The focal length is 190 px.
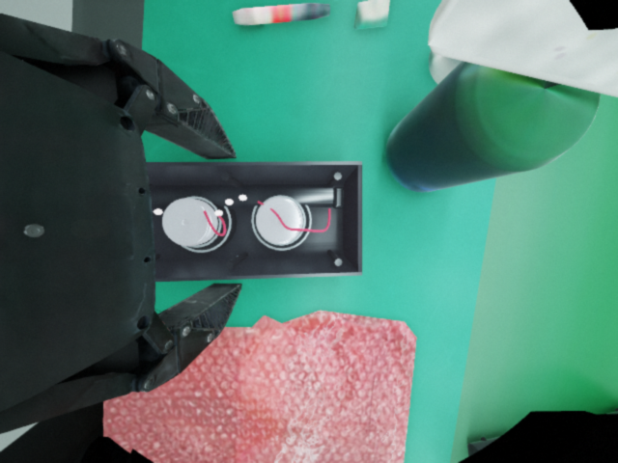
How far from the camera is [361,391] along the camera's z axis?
0.226m

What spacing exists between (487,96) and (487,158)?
0.111 ft

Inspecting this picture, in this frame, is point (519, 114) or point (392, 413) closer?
point (519, 114)

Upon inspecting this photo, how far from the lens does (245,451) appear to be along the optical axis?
8.80 inches

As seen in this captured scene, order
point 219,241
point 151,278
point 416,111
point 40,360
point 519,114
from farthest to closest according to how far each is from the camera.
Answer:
point 219,241
point 416,111
point 519,114
point 151,278
point 40,360

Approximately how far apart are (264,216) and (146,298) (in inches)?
4.32

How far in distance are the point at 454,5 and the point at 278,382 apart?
320mm

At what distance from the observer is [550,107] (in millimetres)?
109

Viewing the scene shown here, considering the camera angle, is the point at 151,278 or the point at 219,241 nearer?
the point at 151,278

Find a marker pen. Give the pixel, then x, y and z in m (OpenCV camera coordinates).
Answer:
(291,12), at (-0.018, -0.217, 0.190)

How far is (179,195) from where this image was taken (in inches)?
7.25

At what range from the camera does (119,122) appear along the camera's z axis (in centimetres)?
6.1

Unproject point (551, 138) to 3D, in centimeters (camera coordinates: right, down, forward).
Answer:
(14.0, -5.4, 11.1)

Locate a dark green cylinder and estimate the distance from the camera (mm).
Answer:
[468,112], 112 mm

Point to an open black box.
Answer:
[319,215]

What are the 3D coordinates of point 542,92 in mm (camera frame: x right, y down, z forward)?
(131, -78, 108)

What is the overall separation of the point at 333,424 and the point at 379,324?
132mm

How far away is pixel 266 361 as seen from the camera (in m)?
0.217

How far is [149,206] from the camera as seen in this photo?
0.070 metres

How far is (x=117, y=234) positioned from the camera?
0.060 meters
